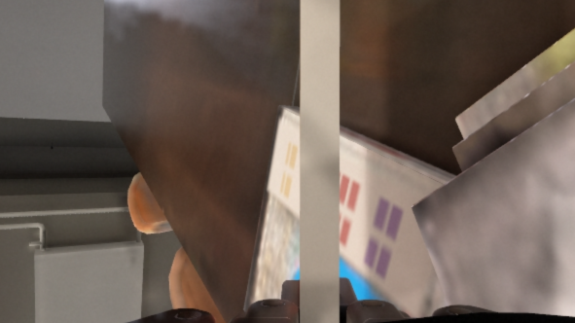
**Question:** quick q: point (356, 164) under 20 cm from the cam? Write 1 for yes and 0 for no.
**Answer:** 0

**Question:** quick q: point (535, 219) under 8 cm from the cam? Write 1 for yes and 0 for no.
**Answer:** 0

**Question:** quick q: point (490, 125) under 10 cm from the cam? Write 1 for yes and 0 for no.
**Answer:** 0

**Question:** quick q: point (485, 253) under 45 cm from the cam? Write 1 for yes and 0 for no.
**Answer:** 1

